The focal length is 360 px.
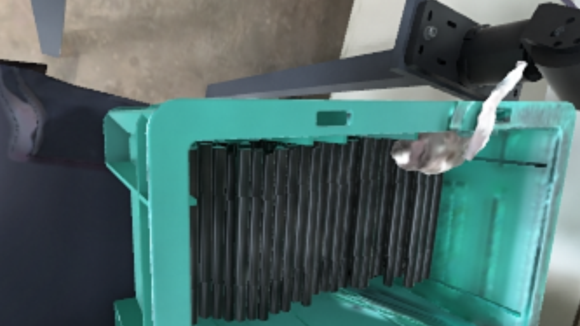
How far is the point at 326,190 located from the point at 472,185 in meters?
0.13

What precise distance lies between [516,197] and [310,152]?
0.539 feet

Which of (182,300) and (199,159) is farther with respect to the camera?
(199,159)

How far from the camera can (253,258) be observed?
27.2 centimetres

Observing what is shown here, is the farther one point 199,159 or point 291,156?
point 291,156

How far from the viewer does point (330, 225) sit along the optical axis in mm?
325

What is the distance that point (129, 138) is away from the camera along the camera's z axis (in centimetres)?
26.5

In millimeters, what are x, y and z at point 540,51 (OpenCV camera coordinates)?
(212, -98, 396)

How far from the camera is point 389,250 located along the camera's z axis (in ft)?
1.19

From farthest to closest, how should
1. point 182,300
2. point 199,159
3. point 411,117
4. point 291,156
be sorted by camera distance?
point 291,156
point 199,159
point 411,117
point 182,300

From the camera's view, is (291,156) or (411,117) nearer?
(411,117)

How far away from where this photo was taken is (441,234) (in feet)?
1.25

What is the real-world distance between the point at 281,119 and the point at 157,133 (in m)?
0.06

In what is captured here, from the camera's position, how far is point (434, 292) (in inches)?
15.24

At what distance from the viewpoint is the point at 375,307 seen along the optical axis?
0.37m

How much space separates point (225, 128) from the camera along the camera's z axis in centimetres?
15.5

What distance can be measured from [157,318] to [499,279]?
0.978 feet

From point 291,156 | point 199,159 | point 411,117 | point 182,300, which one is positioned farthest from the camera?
point 291,156

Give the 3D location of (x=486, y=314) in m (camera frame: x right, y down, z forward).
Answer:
(0.158, 0.131, 0.352)

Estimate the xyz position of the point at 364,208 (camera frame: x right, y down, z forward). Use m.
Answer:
(0.056, 0.040, 0.332)

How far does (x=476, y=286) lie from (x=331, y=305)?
0.12m

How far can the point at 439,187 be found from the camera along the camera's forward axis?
37.0 centimetres

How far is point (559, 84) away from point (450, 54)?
0.339 ft
